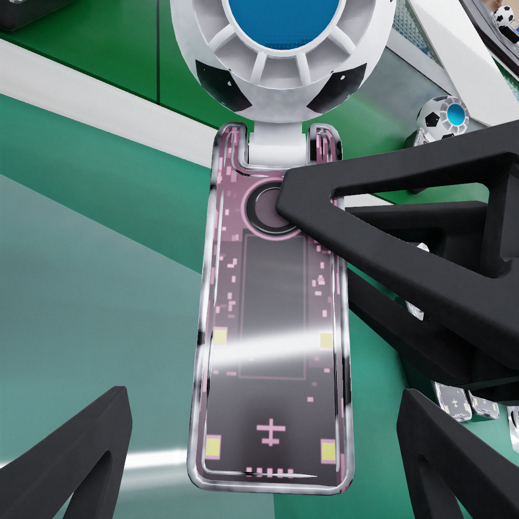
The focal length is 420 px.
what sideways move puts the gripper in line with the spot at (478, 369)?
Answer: Approximately 7 centimeters right.
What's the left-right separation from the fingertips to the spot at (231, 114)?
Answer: From here, 3 centimeters left.
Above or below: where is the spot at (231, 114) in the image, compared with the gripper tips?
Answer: The spot at (231, 114) appears above the gripper tips in the image.
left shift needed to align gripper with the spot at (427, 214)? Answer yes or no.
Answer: no
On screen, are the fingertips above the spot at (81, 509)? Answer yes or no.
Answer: Yes.
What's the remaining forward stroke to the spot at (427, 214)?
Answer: 7 centimeters ahead.
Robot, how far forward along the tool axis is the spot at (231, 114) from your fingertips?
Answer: 30 centimeters.
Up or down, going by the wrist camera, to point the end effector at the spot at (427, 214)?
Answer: Up, as the camera sees it.
